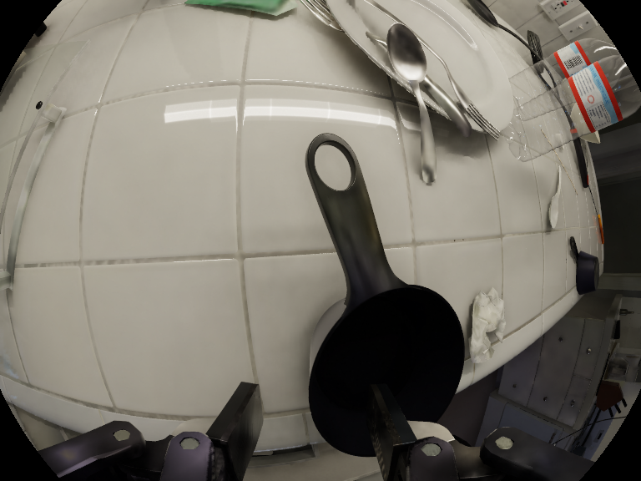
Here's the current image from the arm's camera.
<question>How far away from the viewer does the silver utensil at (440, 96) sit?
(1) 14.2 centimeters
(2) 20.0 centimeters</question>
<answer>(1)</answer>
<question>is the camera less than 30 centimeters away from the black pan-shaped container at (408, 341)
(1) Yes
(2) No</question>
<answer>(1)</answer>
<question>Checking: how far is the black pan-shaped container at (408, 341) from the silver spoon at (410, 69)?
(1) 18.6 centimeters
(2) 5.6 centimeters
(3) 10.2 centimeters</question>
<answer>(1)</answer>
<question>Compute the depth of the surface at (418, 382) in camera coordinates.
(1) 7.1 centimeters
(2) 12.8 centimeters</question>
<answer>(2)</answer>
